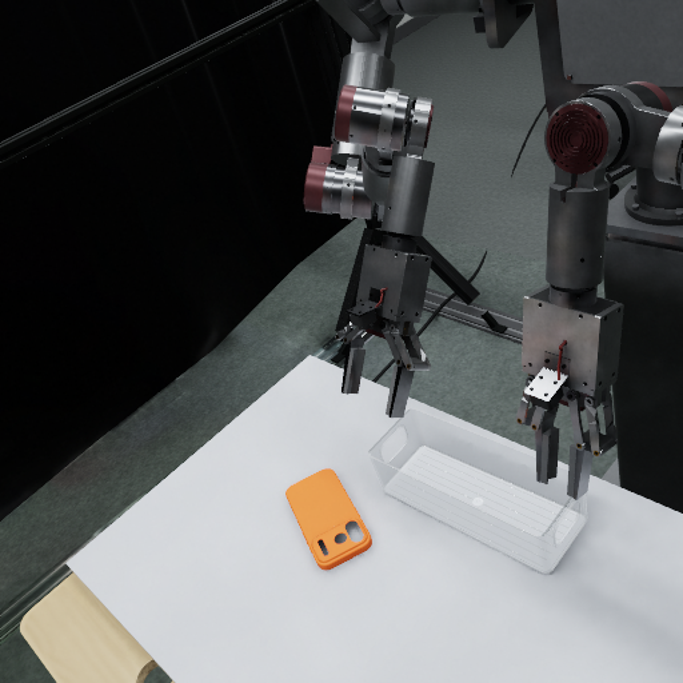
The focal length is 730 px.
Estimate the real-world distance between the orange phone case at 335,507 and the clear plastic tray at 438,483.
13.9 cm
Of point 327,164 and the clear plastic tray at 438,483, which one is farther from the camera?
Point 327,164
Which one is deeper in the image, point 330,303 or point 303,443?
Point 330,303
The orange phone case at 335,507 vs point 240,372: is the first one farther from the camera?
No
